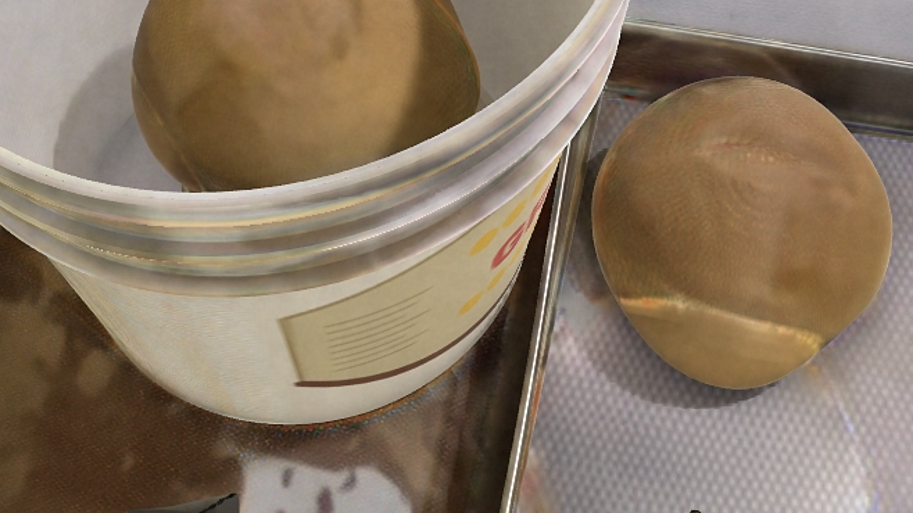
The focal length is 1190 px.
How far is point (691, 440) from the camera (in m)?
0.422
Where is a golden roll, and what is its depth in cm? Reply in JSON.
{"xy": [748, 168], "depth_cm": 40.1}
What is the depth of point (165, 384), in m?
0.431
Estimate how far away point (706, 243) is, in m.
0.400
